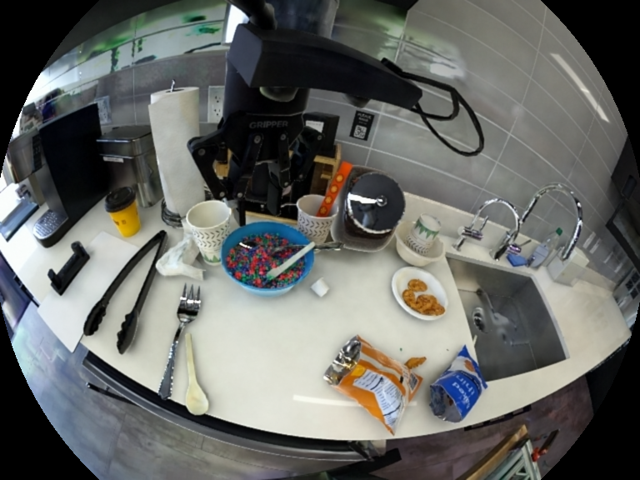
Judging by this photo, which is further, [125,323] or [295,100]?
[125,323]

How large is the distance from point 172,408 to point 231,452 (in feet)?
2.723

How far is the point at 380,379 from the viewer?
0.257m

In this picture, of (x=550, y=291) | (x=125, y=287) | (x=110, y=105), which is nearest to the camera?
(x=125, y=287)

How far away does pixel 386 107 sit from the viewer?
0.479 meters

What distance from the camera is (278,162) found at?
0.206 m

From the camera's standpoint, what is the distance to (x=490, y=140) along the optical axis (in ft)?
1.553

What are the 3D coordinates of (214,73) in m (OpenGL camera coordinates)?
(-0.284, 0.448, -0.441)

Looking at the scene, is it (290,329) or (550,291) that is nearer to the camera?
(290,329)

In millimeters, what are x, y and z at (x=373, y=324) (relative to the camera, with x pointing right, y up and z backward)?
(104, -163, -404)

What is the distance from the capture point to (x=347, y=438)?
240 millimetres

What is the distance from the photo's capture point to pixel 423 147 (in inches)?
20.95

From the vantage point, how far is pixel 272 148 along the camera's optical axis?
0.195 meters

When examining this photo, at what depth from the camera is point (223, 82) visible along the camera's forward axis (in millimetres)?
459

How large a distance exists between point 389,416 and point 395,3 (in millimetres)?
777

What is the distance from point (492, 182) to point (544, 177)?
257 millimetres

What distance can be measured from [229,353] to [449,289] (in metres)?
0.525

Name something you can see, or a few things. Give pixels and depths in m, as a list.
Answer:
- orange snack bag (376, 387): 0.254 m
- pale yellow spoon (198, 404): 0.234 m
- coffee brewer (76, 190): 0.375 m
- paper cup (211, 221): 0.433 m
